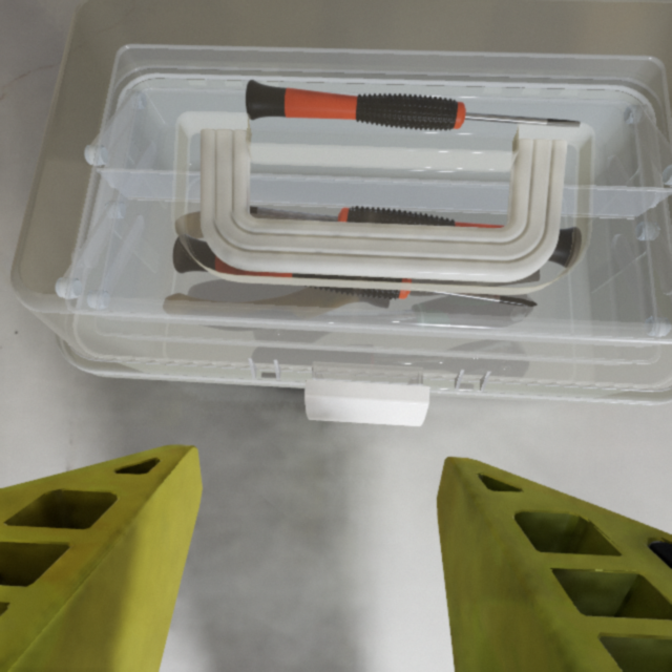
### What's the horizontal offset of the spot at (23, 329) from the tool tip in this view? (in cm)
left: 18.7 cm

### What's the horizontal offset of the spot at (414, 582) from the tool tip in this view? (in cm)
right: 4.1 cm

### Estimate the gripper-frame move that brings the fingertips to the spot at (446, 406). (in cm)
right: 6.1 cm / down: 9.8 cm / forward: 14.5 cm

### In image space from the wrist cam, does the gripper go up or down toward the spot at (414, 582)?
down

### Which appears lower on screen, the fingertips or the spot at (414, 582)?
the spot at (414, 582)

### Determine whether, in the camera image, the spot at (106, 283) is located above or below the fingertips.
above

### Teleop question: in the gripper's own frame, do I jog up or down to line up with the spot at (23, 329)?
down

